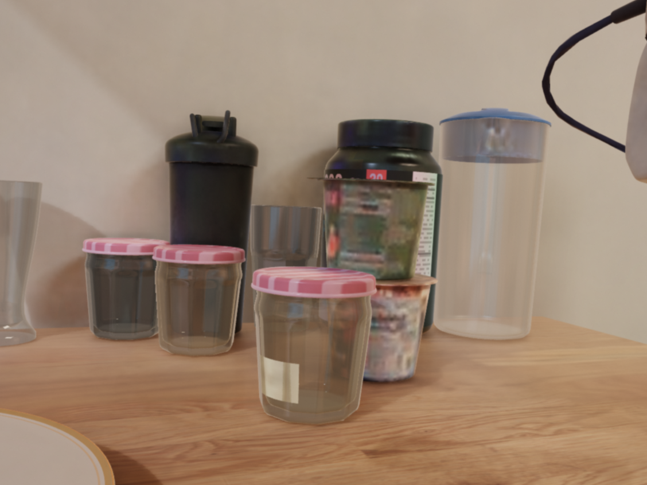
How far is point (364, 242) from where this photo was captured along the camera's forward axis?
50.0 centimetres

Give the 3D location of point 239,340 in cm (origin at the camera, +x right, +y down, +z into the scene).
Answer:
(-8.5, 9.8, 64.5)

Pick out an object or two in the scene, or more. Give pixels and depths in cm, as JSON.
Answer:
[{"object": "clear tall glass", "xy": [7, 216], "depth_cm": 56.9}, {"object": "green cup", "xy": [382, 230], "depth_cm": 49.7}, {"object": "glass jar", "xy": [194, 294], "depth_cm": 55.7}]

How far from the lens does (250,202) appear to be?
666 mm

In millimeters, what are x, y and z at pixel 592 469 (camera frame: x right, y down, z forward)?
(151, 128, 359)

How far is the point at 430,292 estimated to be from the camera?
697 millimetres

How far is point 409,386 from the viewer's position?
0.507 m

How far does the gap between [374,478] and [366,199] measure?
0.224 meters

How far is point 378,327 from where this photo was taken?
50.3 centimetres

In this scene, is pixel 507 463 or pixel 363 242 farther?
pixel 363 242

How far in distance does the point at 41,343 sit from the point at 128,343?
0.078 metres

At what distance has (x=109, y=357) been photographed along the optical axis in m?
0.556

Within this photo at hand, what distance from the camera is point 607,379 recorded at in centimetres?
55.5

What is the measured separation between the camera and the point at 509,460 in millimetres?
368

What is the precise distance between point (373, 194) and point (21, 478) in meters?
0.308

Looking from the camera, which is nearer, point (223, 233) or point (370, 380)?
point (370, 380)

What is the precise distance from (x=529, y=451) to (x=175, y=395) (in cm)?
24.3

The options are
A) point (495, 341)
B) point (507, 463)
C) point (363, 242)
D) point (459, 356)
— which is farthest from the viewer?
point (495, 341)
